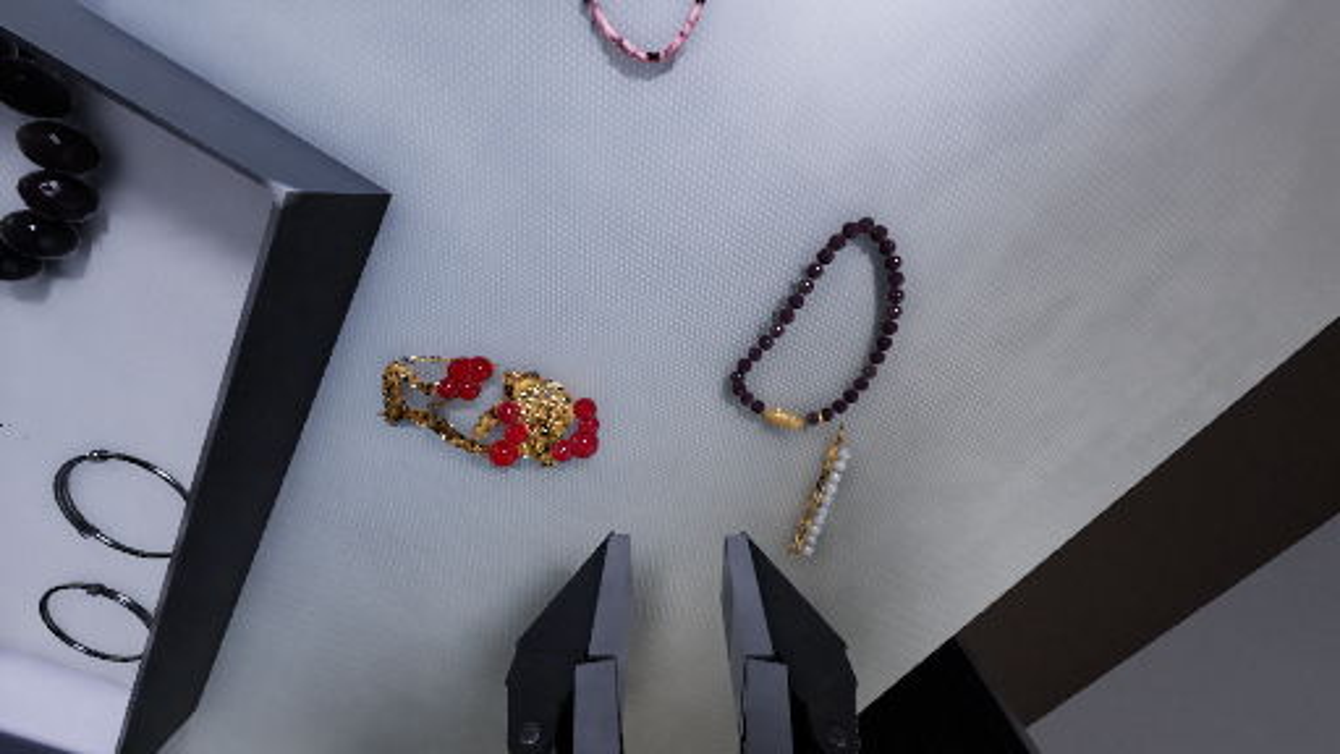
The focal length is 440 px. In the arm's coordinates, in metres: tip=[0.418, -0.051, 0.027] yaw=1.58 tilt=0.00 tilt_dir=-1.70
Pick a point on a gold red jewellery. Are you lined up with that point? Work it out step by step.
Gold red jewellery: at (548, 443)
Going straight down, the gripper lands at: (675, 468)
Error right in the image ≈ -0.050 m
Error up in the image ≈ 0.015 m
Image right, in the arm's axes = (cos(yaw), sin(yaw)) = (cos(1.58), sin(1.58)) = (-0.009, 1.000)
Image up, in the arm's axes = (-sin(yaw), cos(yaw)) = (-1.000, -0.009)
Move = error right × image right + error up × image up = -0.050 × (-0.009, 1.000) + 0.015 × (-1.000, -0.009) = (-0.015, -0.050) m
New position = tip + move = (0.418, -0.051) + (-0.015, -0.050) = (0.403, -0.101) m
Distance to move = √((-0.015)² + (-0.050)²) = 0.052 m
Lined up (within 0.02 m)? 0.052 ≥ 0.02, so no
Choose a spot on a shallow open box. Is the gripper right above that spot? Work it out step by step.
Shallow open box: at (200, 255)
Going straight down, the gripper lands at: (675, 468)
Error right in the image ≈ -0.160 m
Error up in the image ≈ 0.085 m
Image right, in the arm's axes = (cos(yaw), sin(yaw)) = (cos(1.58), sin(1.58)) = (-0.009, 1.000)
Image up, in the arm's axes = (-sin(yaw), cos(yaw)) = (-1.000, -0.009)
Move = error right × image right + error up × image up = -0.160 × (-0.009, 1.000) + 0.085 × (-1.000, -0.009) = (-0.084, -0.161) m
New position = tip + move = (0.418, -0.051) + (-0.084, -0.161) = (0.334, -0.212) m
Distance to move = √((-0.084)² + (-0.161)²) = 0.182 m
Lined up (within 0.02 m)? 0.182 ≥ 0.02, so no
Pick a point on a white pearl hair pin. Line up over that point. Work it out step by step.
White pearl hair pin: at (836, 456)
Going straight down, the gripper lands at: (675, 468)
Error right in the image ≈ 0.064 m
Error up in the image ≈ 0.008 m
Image right, in the arm's axes = (cos(yaw), sin(yaw)) = (cos(1.58), sin(1.58)) = (-0.009, 1.000)
Image up, in the arm's axes = (-sin(yaw), cos(yaw)) = (-1.000, -0.009)
Move = error right × image right + error up × image up = 0.064 × (-0.009, 1.000) + 0.008 × (-1.000, -0.009) = (-0.009, 0.064) m
New position = tip + move = (0.418, -0.051) + (-0.009, 0.064) = (0.409, 0.013) m
Distance to move = √((-0.009)² + 0.064²) = 0.065 m
Lined up before the move (within 0.02 m)? 0.065 ≥ 0.02, so no
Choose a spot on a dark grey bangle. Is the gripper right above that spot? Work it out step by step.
Dark grey bangle: at (66, 469)
Going straight down, the gripper lands at: (675, 468)
Error right in the image ≈ -0.244 m
Error up in the image ≈ 0.002 m
Image right, in the arm's axes = (cos(yaw), sin(yaw)) = (cos(1.58), sin(1.58)) = (-0.009, 1.000)
Image up, in the arm's axes = (-sin(yaw), cos(yaw)) = (-1.000, -0.009)
Move = error right × image right + error up × image up = -0.244 × (-0.009, 1.000) + 0.002 × (-1.000, -0.009) = (0.000, -0.244) m
New position = tip + move = (0.418, -0.051) + (0.000, -0.244) = (0.418, -0.295) m
Distance to move = √(0.000² + (-0.244)²) = 0.244 m
Lined up (within 0.02 m)? 0.244 ≥ 0.02, so no
